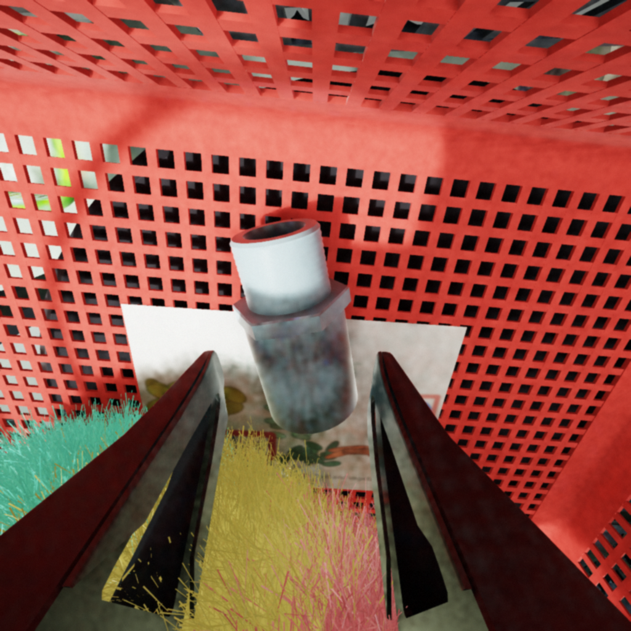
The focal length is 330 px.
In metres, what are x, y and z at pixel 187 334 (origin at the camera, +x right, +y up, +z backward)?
(-0.048, -0.007, -0.124)

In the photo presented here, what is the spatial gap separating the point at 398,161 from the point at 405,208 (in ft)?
0.06

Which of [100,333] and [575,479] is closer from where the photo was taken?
[100,333]

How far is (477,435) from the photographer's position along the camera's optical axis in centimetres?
14.7

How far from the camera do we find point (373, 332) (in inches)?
4.83

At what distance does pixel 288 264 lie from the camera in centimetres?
8.3

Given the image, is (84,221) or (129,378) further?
(129,378)

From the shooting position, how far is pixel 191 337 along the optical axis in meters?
0.12

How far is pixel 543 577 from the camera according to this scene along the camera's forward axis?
43mm

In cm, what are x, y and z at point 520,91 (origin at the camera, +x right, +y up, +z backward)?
(3.8, 4.1, -6.1)

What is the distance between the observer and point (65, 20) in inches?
1.92

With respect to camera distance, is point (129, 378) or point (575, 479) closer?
point (129, 378)

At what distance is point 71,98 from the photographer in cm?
9.0

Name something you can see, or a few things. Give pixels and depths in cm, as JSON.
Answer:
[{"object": "pipe adapter", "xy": [307, 361], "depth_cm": 9.2}, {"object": "red mesh basket", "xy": [586, 495], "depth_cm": 15.9}, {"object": "multicolor feather duster", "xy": [251, 556], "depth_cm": 8.9}]

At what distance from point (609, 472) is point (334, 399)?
0.463 ft

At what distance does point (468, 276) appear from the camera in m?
0.11

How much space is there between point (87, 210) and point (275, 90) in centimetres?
7.2

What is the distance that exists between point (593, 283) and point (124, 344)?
0.582 ft
